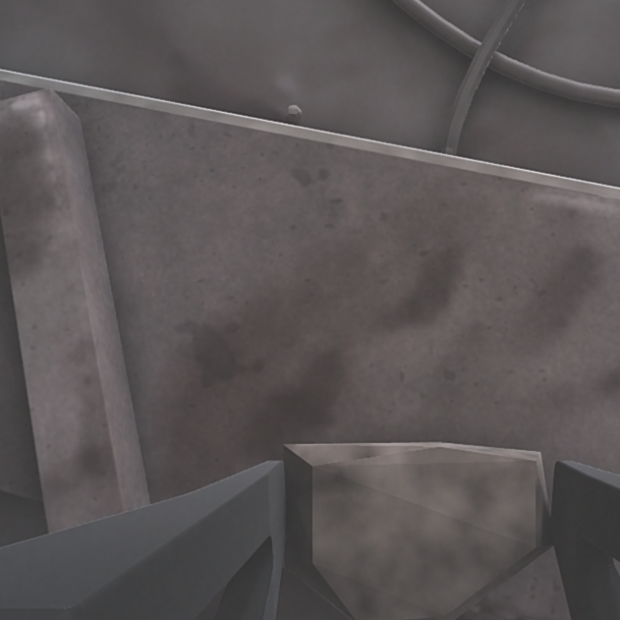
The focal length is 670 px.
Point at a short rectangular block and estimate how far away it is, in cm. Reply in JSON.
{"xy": [56, 245], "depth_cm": 14.8}
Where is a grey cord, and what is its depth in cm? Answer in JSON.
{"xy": [490, 48], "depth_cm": 18.8}
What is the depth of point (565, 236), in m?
0.164
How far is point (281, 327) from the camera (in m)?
0.159
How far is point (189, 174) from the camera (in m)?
0.168
